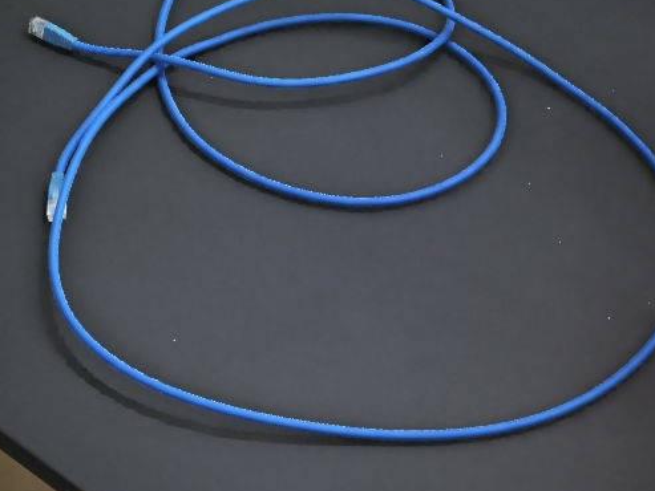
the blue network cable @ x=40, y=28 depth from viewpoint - 1.76 m.
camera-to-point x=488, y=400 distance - 1.51 m.
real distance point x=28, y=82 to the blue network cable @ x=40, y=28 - 0.05 m.
